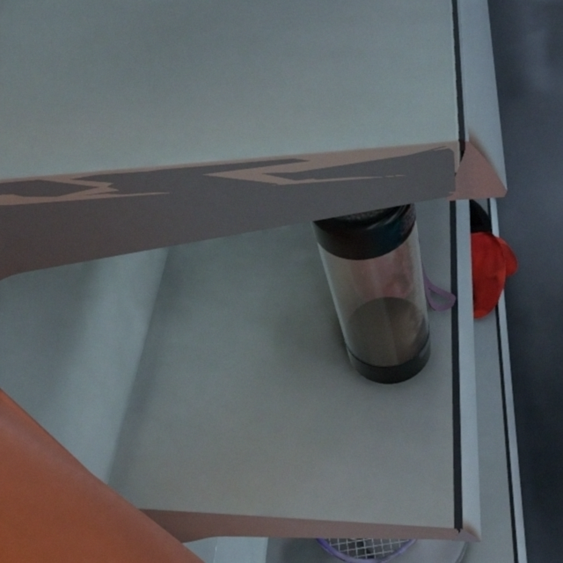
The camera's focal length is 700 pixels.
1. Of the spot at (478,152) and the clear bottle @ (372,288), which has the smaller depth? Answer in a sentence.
The closer one is the spot at (478,152).
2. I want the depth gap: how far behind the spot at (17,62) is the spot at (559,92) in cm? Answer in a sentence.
That's about 143.6 cm.
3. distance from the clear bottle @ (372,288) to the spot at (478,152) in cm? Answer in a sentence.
It comes to 26.5 cm.
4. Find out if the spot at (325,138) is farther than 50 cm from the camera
no
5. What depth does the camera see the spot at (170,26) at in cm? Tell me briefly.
Maybe 32.9 cm.
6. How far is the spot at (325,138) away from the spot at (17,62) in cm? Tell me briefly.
Somewhere around 17.4 cm.
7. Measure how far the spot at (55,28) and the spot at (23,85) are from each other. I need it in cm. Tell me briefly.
Approximately 4.5 cm.
